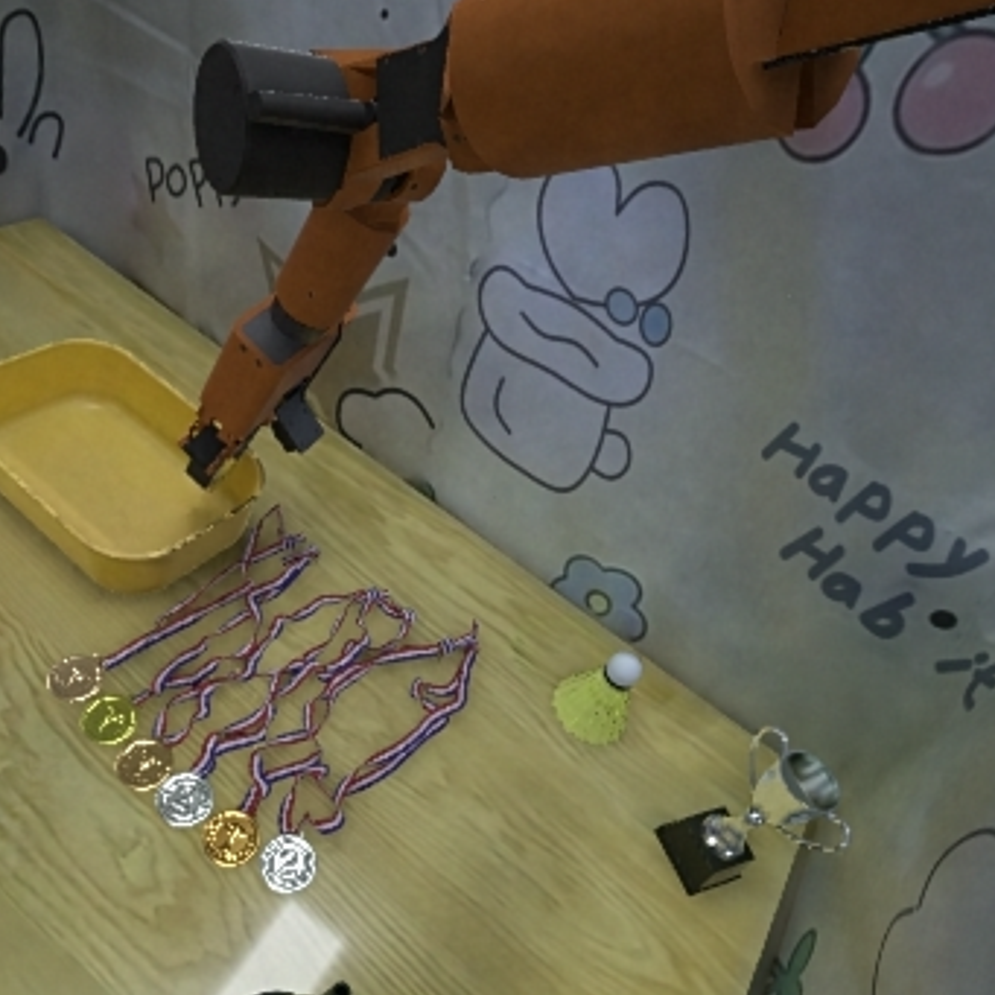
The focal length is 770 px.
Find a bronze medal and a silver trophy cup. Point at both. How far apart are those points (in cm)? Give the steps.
Bronze medal: at (153, 763), depth ≈ 52.9 cm
Silver trophy cup: at (792, 800), depth ≈ 48.3 cm
Gap in the image plane ≈ 41.5 cm
Depth gap = 52.9 − 48.3 = 4.6 cm
Straight-line distance = √(gap in the image plane² + depth gap²) = √(41.5² + 4.6²) = 41.8 cm
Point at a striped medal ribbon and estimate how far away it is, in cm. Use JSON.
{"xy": [266, 590], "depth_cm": 64.4}
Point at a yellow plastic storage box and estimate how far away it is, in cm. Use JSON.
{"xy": [45, 433], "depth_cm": 69.8}
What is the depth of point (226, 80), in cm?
28.7
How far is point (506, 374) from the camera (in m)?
0.657
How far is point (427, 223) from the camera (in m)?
0.619
